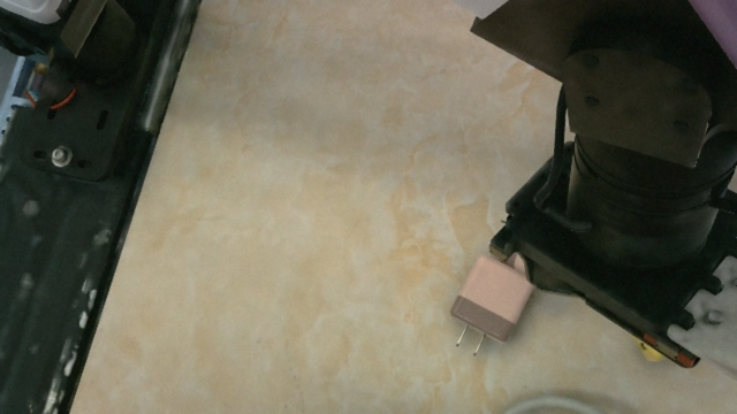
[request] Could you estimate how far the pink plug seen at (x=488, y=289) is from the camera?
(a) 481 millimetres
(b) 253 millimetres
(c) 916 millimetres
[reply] a
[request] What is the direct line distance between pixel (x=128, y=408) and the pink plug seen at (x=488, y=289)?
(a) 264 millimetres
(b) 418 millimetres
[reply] a
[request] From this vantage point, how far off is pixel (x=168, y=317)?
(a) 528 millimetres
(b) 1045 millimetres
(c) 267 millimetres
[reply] a
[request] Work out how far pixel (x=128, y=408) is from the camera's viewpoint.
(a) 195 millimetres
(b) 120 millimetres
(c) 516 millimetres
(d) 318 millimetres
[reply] c
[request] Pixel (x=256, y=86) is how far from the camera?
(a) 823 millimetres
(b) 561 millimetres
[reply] b
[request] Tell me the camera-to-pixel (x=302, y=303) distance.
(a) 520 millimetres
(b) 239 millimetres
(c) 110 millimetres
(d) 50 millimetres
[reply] a
